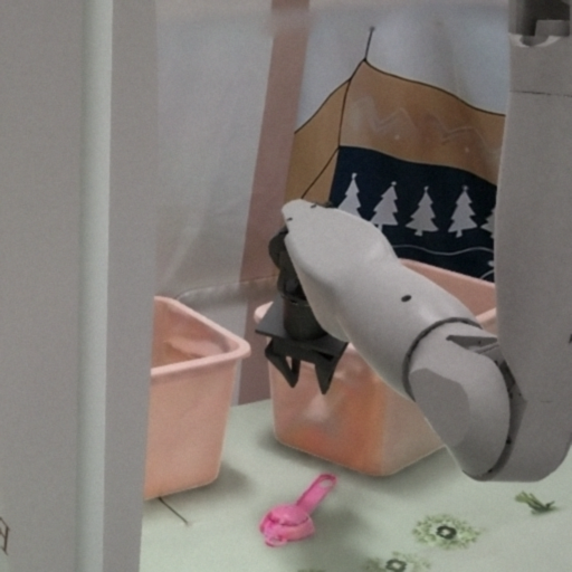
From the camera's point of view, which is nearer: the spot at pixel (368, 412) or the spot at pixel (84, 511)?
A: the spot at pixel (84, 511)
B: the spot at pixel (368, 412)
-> A
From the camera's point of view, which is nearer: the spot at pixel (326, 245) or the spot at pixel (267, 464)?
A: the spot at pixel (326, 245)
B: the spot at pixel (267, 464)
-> A
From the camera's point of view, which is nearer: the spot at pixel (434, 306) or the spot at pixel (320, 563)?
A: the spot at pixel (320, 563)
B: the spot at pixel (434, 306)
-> B
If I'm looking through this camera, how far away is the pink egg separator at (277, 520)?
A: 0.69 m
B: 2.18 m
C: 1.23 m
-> B
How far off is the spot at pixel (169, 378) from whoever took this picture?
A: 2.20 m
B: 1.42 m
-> A
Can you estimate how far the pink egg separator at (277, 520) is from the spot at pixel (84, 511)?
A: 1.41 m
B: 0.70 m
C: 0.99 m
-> B
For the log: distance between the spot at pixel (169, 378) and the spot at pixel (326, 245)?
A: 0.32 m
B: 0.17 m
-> A
